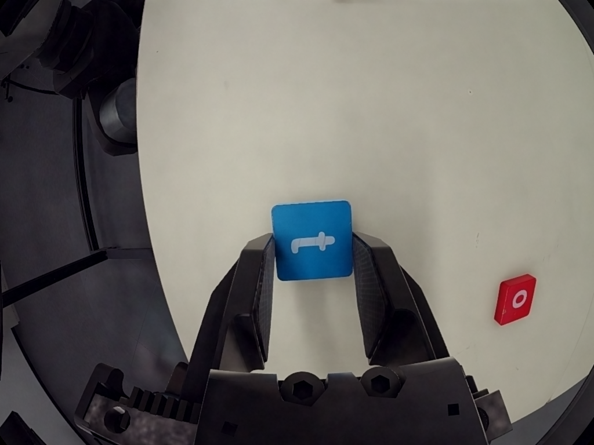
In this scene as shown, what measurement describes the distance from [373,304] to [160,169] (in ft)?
0.46

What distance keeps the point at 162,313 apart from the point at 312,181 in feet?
4.08

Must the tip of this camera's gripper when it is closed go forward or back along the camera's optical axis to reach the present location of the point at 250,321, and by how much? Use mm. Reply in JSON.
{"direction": "back", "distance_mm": 52}

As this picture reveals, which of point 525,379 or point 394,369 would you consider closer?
point 394,369

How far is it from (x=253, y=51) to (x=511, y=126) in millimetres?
167

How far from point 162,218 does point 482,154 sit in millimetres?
201

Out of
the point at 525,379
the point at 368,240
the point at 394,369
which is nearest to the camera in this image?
the point at 394,369

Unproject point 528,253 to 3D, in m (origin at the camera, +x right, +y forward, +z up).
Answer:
(0.164, 0.124, -0.022)

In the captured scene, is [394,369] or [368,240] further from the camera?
[368,240]

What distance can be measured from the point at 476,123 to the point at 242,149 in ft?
0.46

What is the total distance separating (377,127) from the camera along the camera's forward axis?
0.403 feet

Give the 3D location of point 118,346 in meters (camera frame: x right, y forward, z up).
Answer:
(-1.122, 1.172, -0.779)

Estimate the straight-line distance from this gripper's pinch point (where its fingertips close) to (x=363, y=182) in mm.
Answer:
45

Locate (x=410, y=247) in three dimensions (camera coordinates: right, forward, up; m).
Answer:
(0.065, 0.133, -0.014)

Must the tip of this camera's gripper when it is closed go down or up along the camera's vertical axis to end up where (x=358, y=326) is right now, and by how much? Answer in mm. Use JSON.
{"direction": "down", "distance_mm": 59}

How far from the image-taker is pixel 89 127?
0.94 m

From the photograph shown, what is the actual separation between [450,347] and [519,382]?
132 millimetres

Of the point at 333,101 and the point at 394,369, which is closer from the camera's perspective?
the point at 394,369

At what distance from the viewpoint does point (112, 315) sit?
3.694 feet

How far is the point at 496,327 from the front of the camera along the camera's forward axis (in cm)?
13.6

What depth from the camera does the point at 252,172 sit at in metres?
0.13

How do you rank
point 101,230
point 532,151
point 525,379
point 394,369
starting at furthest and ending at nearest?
point 101,230
point 525,379
point 532,151
point 394,369

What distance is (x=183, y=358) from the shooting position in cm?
111.4

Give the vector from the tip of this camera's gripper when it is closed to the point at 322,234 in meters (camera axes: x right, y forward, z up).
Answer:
(0.003, -0.007, 0.001)

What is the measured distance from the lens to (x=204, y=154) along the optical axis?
0.440 ft

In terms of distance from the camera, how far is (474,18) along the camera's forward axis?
0.10m

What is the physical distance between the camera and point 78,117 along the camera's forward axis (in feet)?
2.69
